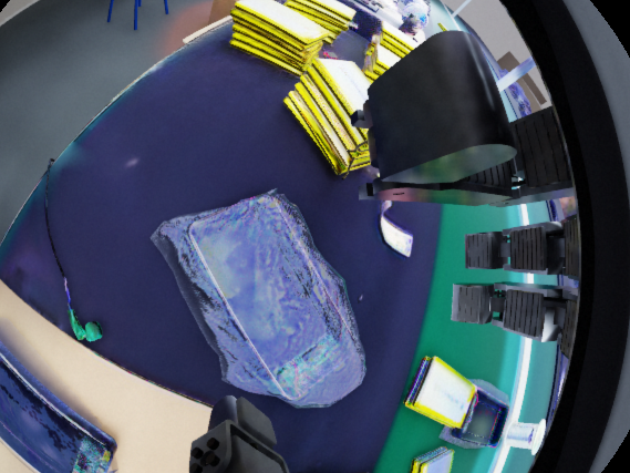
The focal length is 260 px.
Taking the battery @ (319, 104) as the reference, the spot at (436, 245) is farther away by 8.3 centimetres.
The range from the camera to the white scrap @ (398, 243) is 27.5 centimetres.
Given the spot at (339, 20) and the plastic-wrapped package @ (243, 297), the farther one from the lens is the spot at (339, 20).
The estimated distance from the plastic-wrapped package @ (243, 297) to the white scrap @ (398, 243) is 17.7 centimetres.
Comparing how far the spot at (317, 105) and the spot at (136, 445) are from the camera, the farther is the spot at (317, 105).
